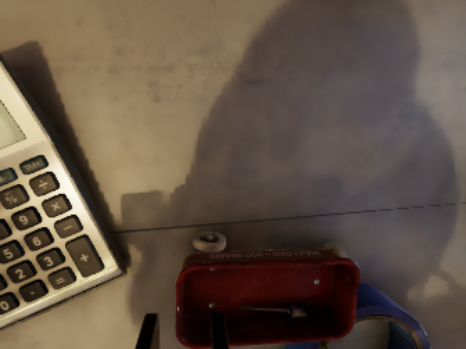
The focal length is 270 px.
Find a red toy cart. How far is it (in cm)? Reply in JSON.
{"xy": [326, 292], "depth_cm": 16.6}
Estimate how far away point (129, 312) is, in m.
0.180
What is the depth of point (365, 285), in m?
0.194
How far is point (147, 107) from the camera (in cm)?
16.6
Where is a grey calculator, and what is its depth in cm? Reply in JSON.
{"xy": [15, 197], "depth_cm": 14.6}
